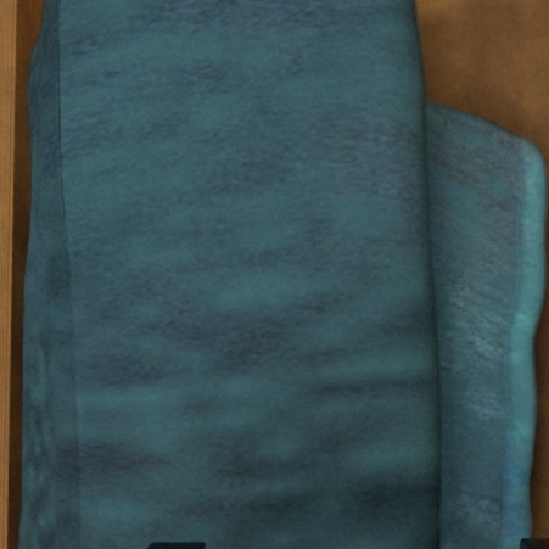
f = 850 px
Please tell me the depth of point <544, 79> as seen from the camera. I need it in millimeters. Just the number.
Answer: 158
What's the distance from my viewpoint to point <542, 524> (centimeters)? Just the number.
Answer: 15.2
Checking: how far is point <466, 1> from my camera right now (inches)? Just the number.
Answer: 6.6
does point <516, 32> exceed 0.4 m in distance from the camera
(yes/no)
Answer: No
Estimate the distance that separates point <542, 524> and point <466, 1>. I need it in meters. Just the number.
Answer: 0.101
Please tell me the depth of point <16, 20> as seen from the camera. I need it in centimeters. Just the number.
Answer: 20.8
